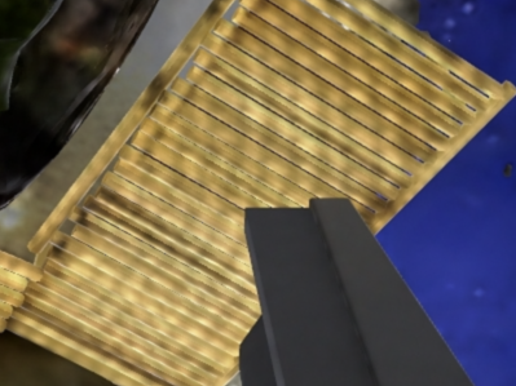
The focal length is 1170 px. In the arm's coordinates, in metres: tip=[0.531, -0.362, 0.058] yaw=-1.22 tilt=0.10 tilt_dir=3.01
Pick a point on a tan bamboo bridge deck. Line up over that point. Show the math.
Tan bamboo bridge deck: pixel (137, 313)
Spot straight below the gripper: (136, 23)
Gap right in the picture ≈ 0.001 m
Gap up in the picture ≈ -0.058 m
Picture right, in the arm's axes = (cos(yaw), sin(yaw)) = (cos(-1.22), sin(-1.22)) = (0.344, -0.939)
Picture up, in the arm's axes = (-sin(yaw), cos(yaw)) = (0.939, 0.344)
Move = gap right × picture right + gap up × picture up = 0.001 × (0.344, -0.939) + (-0.058) × (0.939, 0.344) = (-0.054, -0.021) m
New position = tip + move = (0.531, -0.362) + (-0.054, -0.021) = (0.477, -0.383) m
Distance to move = √((-0.054)² + (-0.021)²) = 0.058 m
Already lined up (within 0.02 m)? 0.058 ≥ 0.02, so no
